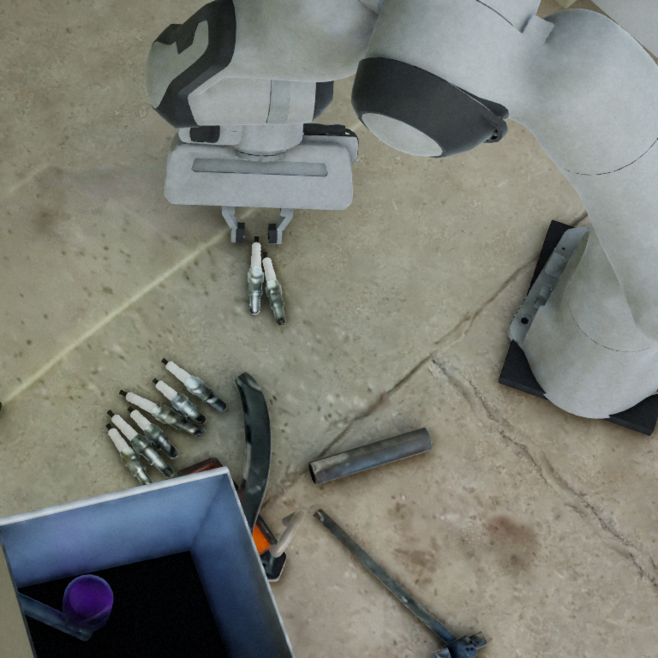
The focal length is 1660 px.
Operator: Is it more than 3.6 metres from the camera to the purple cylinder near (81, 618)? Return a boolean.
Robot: false
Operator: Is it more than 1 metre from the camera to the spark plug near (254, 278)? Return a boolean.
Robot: true
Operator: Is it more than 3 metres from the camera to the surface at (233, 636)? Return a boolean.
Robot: false
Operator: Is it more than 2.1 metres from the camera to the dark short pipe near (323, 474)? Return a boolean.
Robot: false
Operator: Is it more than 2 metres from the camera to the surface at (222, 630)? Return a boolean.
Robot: false
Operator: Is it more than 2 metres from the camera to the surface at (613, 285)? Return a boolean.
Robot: false
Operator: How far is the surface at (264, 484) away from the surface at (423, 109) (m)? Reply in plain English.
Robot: Straight-line distance, the surface at (264, 484) to the surface at (423, 109): 0.57 metres.
